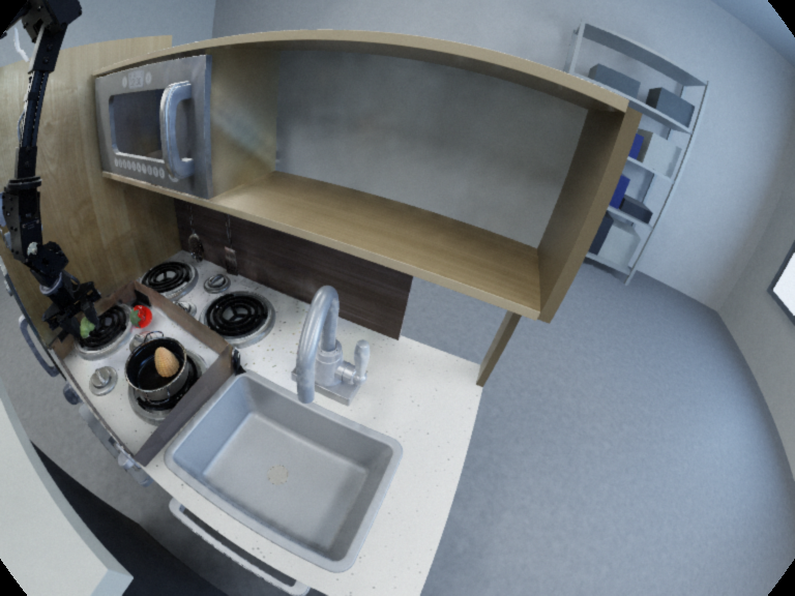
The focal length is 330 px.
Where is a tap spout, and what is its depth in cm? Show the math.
Pixel: (328, 304)
Opposite edges: (302, 403), (331, 286)
Span in pixels = √((331 − 302)² + (403 − 286)²) = 121 px
Actual span ≈ 12.0 cm
Depth = focal length × actual span ÷ span in pixels = 330 × 12.0 ÷ 121 = 32.7 cm
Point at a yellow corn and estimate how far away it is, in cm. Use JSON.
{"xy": [169, 367], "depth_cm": 36.2}
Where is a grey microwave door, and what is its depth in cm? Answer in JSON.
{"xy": [153, 111], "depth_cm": 28.3}
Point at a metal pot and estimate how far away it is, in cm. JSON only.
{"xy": [151, 388], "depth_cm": 34.5}
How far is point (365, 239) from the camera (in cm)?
30.0
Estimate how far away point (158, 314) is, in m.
0.47
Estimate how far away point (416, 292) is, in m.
1.68
